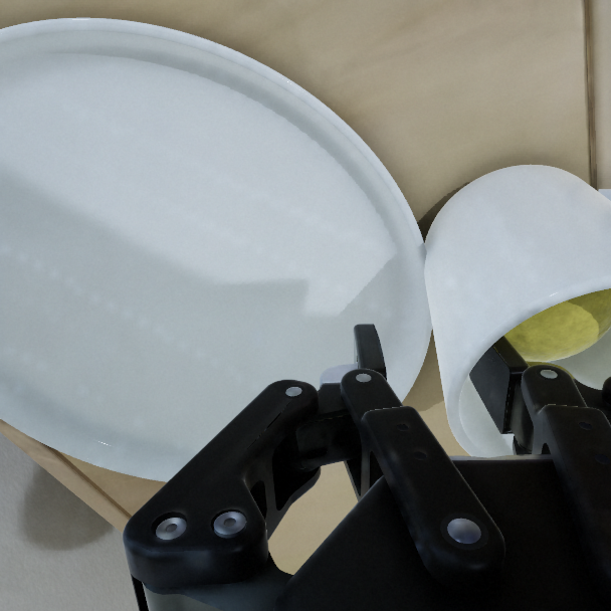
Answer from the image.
Left of the end effector or right of it, where's point (34,358)? Reply in plain English.
=> Left, judging by the image.
Left of the end effector or right of it, where's point (354,165)? Reply in plain English.
=> Left, judging by the image.
Left of the end effector or right of it, where's point (372,57)? Reply in plain English.
=> Left, judging by the image.
Quick one: depth of point (34,358) (cm)? Reply in plain English.
=> Approximately 27.2 cm.
Report the distance point (372,57) lies ahead of the fingertips along the gripper's heading. I need it in cm. Reply in plain English.
=> 4.9 cm along the approach axis.
on the wrist cam picture how far up or down is point (34,358) from where the fingers aim
I need it in cm. Reply in plain English.
=> 4.9 cm down.
